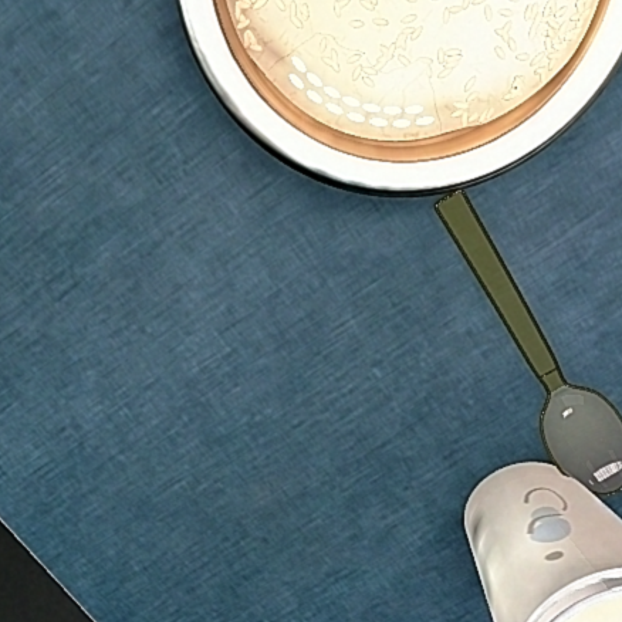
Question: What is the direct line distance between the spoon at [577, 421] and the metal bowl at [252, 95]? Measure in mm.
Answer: 182 millimeters

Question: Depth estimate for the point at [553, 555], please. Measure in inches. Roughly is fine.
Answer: 9 inches

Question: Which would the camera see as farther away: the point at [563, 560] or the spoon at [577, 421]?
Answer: The spoon at [577, 421]

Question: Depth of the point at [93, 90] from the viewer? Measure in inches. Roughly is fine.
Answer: 9 inches

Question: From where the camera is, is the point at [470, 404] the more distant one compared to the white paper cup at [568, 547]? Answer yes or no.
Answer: Yes

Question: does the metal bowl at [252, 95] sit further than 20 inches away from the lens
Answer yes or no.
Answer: No

